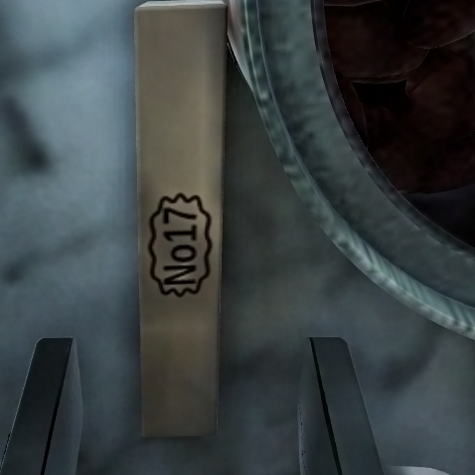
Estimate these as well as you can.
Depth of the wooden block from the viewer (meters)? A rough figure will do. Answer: about 0.12 m
